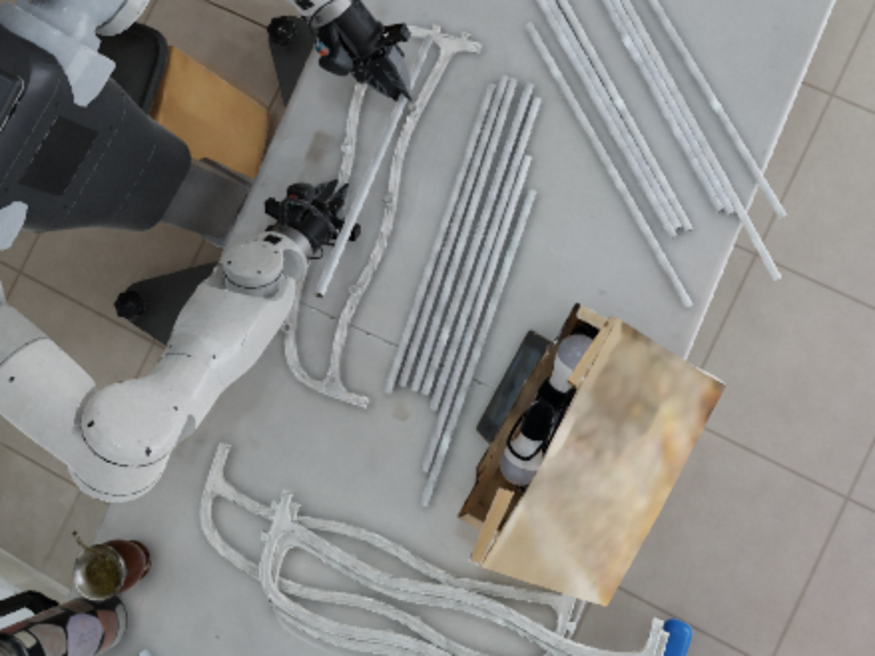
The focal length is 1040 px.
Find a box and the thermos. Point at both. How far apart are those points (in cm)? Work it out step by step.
Box: pixel (648, 403), depth ≈ 130.0 cm
Thermos: pixel (38, 655), depth ≈ 136.2 cm
Offset across the image ≈ 85.8 cm
Depth offset = 136.2 - 130.0 = 6.2 cm
Total distance = sqrt(offset across the image^2 + depth offset^2) = sqrt(85.8^2 + 6.2^2) = 86.0 cm
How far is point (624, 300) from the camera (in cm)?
153.6
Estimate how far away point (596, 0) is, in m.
1.59
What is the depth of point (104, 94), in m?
1.22
